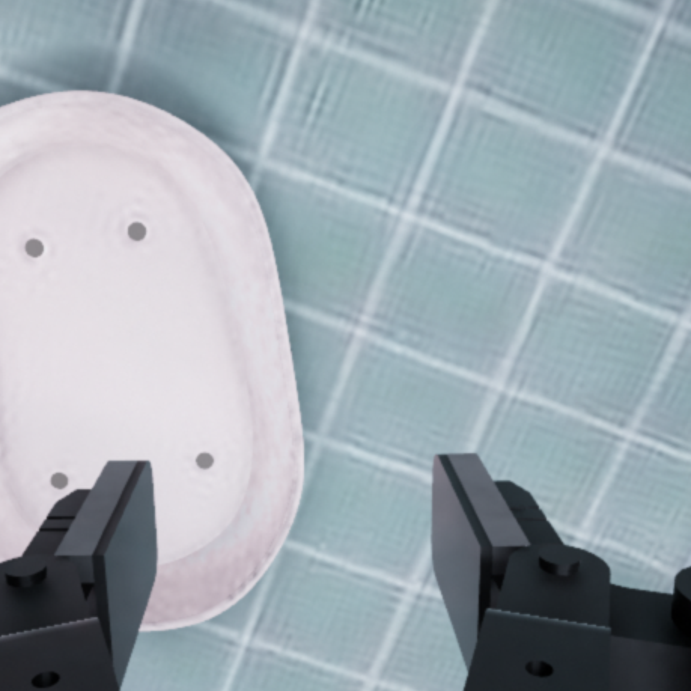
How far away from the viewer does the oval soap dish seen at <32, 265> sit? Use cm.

Approximately 27.3 centimeters

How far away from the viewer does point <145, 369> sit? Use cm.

Approximately 28.3 centimeters

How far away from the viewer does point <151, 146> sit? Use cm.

Approximately 25.9 centimeters

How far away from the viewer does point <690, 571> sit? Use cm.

Approximately 11.1 centimeters

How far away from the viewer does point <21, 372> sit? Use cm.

Approximately 28.1 centimeters

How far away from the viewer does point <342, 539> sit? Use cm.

Approximately 30.4 centimeters

